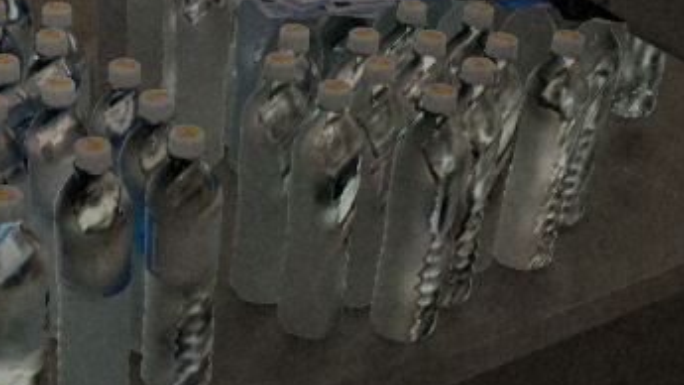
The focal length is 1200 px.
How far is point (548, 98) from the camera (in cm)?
113.1
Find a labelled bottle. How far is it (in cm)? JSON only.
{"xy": [22, 302], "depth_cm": 86.0}
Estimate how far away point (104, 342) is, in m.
0.977
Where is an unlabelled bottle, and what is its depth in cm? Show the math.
Pixel: (316, 229)
Opposite edges: (287, 205), (356, 212)
Apparent size = √((356 - 287)² + (212 - 205)²) = 69 px
Actual size ≈ 6.1 cm
Distance = focal length × actual size / apparent size = 1200 × 6.1 / 69 = 106.1 cm
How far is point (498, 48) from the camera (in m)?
1.105
